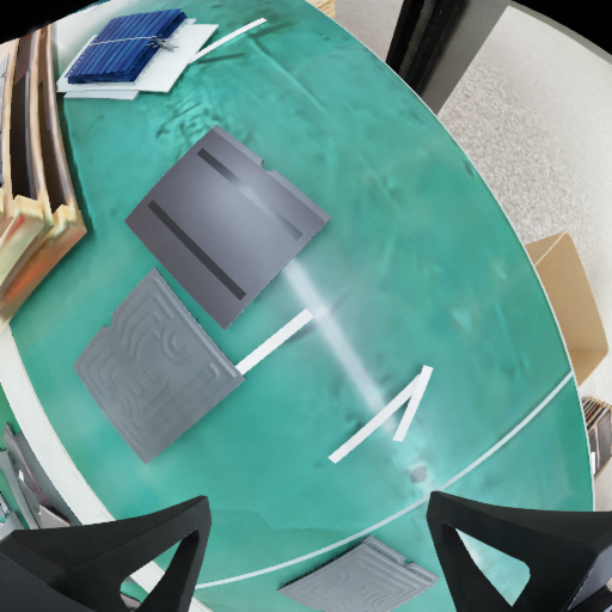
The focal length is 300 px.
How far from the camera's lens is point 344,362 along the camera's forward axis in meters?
0.131

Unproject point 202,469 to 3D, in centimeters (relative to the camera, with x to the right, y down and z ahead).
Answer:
(-5.3, 8.4, 13.2)

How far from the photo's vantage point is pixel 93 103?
135 mm

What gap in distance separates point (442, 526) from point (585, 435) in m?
0.156

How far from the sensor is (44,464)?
5.20 inches

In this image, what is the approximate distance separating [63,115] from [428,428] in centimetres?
31.1

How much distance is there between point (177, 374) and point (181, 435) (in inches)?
1.31

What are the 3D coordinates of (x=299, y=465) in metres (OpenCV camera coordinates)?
(-0.003, 0.078, 0.131)

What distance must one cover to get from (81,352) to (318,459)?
0.460 ft

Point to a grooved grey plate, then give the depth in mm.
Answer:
(384, 592), 124 mm

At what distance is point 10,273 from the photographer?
0.103 m

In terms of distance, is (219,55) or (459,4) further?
(459,4)

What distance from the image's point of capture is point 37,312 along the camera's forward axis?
13.4 centimetres

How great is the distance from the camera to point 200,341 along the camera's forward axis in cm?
12.9

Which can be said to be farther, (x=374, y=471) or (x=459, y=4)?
(x=459, y=4)

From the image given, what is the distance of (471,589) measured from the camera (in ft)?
0.172

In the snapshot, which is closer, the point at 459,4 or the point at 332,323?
the point at 332,323

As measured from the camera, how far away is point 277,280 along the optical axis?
132 millimetres
